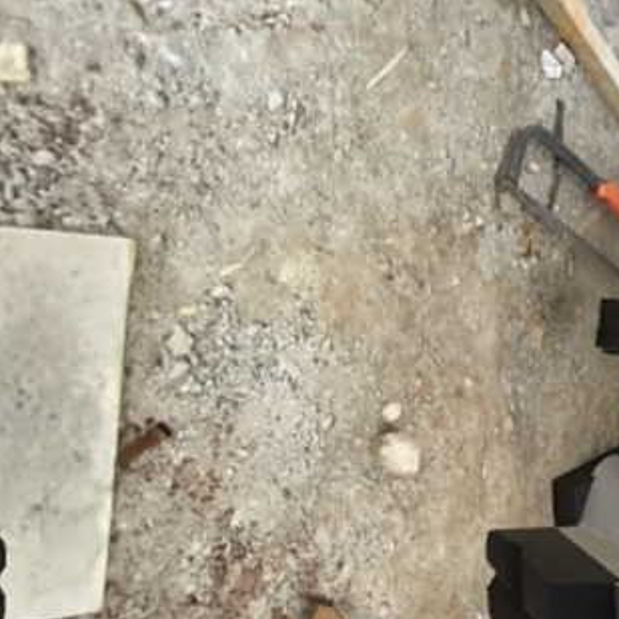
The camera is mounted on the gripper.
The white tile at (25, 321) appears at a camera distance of 29.0 centimeters.
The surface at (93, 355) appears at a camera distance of 31.5 centimeters.
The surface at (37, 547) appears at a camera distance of 30.6 centimeters.
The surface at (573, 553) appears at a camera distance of 8.0 centimeters.
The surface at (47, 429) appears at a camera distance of 30.3 centimeters.
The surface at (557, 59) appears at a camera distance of 60.6 centimeters.
